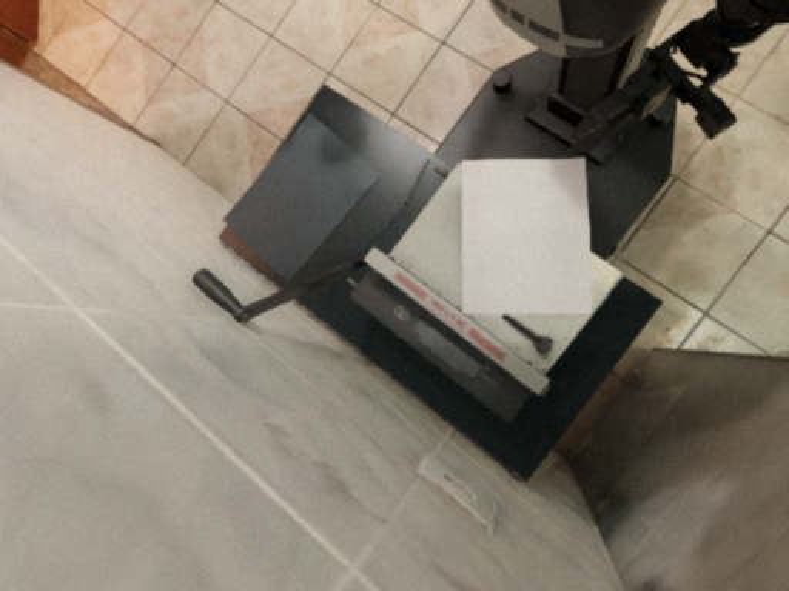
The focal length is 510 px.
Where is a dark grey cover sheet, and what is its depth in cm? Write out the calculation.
Position in the image: (275, 222)
Endpoints: (254, 250), (345, 143)
Apparent size = √((345 - 254)² + (250 - 143)²) = 140 px
Real size ≈ 30.0 cm
Depth = focal length × real size / apparent size = 510 × 30.0 / 140 = 109.3 cm
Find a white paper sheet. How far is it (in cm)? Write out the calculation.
Position in the image: (550, 236)
Endpoints: (527, 158), (527, 313)
Apparent size = 313 - 158 = 155 px
Real size ≈ 27.7 cm
Depth = focal length × real size / apparent size = 510 × 27.7 / 155 = 91.1 cm
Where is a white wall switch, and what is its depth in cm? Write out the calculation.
Position in the image: (436, 464)
Endpoints: (423, 458), (492, 517)
Apparent size = √((492 - 423)² + (517 - 458)²) = 91 px
Real size ≈ 11.7 cm
Depth = focal length × real size / apparent size = 510 × 11.7 / 91 = 65.6 cm
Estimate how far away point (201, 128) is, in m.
2.052
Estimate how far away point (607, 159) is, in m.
1.399
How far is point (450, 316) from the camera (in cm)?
82.9
